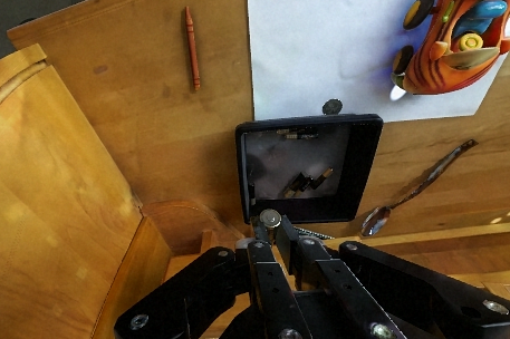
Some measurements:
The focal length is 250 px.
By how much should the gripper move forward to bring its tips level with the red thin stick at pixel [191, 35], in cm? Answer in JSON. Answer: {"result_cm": 15.7}
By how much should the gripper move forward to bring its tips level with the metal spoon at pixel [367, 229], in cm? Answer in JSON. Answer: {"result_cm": 24.4}
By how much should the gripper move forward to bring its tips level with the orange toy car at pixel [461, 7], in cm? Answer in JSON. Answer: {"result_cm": 9.1}
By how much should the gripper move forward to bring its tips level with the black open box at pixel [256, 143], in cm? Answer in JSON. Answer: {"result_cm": 20.3}
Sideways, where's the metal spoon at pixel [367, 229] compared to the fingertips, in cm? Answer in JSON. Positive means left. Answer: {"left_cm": -22.7}
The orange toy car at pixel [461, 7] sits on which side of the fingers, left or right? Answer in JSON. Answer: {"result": "right"}
